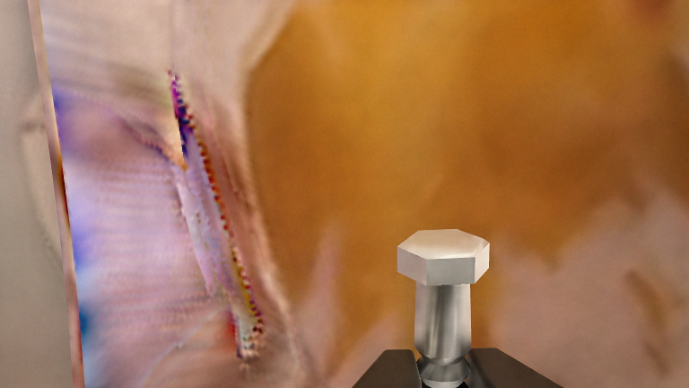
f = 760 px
1. Work out how far the coach screw at (440, 348) is from the point at (161, 204). I need it in cm. Digits only.
6.5
2. please estimate depth for the coach screw at (440, 348)
I need it in cm. Digits only.
9.6
3. need distance the point at (562, 118) to the point at (583, 346)
I need it in cm. Digits only.
4.8
4. Less than 10 cm between the lens and the point at (562, 118)? Return a boolean.
False
